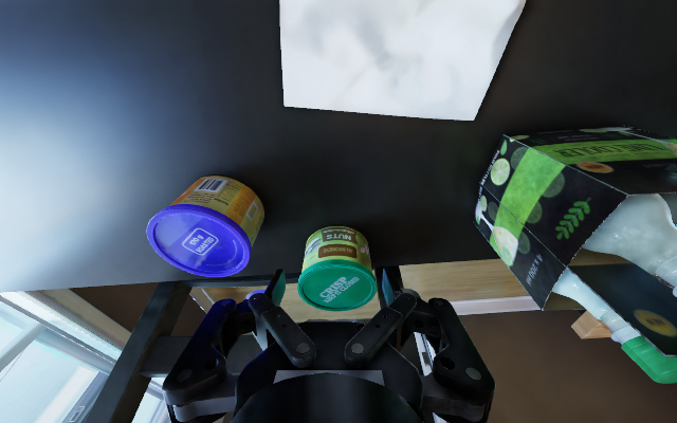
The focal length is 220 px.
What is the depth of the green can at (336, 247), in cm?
26.1
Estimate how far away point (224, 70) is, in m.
0.173
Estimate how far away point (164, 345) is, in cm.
31.4
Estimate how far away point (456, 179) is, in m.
0.232
